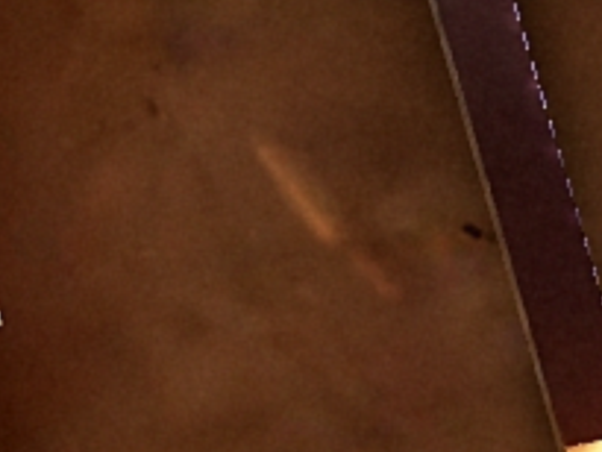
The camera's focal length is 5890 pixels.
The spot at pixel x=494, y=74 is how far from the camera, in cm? 189 cm.
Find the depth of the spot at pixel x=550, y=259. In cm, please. 184 cm.
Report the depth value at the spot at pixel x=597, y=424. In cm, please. 180 cm.
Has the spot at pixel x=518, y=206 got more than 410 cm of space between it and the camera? No.
